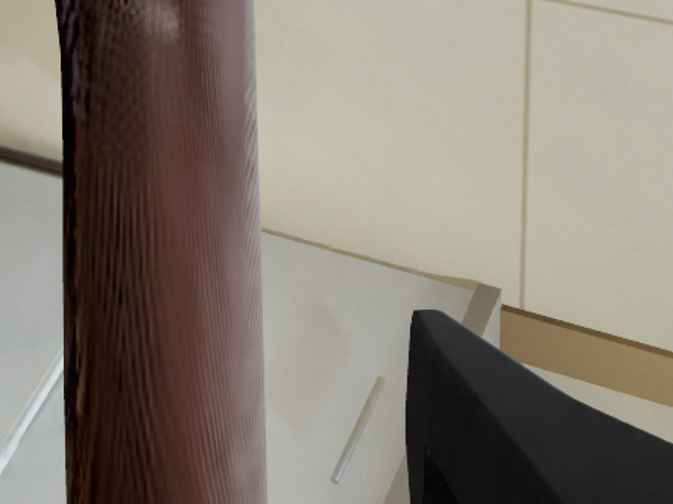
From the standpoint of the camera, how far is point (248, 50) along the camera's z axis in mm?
162

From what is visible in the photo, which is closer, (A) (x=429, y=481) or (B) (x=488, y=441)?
(B) (x=488, y=441)

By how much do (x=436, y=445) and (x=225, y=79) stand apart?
0.064m

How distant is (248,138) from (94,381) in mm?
36

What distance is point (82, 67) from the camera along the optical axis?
0.147 metres

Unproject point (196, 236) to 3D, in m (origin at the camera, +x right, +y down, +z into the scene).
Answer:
(-0.016, -0.002, 0.153)

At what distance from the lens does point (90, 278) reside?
0.150 m

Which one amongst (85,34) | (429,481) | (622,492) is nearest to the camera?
(622,492)

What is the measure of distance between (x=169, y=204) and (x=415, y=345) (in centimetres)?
4.0

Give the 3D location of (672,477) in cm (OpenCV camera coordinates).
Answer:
(1.9, 1.3, 7.6)

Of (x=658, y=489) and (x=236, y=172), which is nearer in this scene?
(x=658, y=489)

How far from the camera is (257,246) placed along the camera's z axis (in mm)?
170

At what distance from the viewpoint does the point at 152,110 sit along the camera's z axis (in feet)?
0.477

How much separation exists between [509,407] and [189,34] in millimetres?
73

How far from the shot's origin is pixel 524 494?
78mm

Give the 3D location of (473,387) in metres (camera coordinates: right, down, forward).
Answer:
(0.010, 0.010, 0.095)

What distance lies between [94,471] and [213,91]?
0.047 metres

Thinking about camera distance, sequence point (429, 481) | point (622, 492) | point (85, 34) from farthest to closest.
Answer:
1. point (85, 34)
2. point (429, 481)
3. point (622, 492)

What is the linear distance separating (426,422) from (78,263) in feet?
0.180

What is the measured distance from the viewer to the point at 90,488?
0.155 m

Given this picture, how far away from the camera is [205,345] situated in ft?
0.516

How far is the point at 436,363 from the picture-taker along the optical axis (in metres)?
0.106
